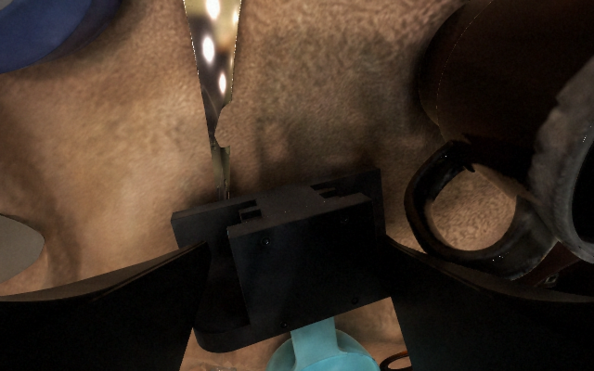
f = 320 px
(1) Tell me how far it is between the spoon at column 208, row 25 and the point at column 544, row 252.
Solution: 13 centimetres.
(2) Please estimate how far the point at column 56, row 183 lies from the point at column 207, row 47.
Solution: 9 centimetres.
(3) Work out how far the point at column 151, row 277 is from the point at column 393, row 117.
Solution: 11 centimetres.
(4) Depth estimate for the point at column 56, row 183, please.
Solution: 14 centimetres.
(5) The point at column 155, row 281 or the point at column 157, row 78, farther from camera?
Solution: The point at column 157, row 78.
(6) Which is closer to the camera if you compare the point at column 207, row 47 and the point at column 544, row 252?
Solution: The point at column 544, row 252.
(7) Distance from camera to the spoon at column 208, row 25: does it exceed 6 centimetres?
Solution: Yes.
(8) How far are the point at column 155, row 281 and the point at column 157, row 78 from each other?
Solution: 8 centimetres.
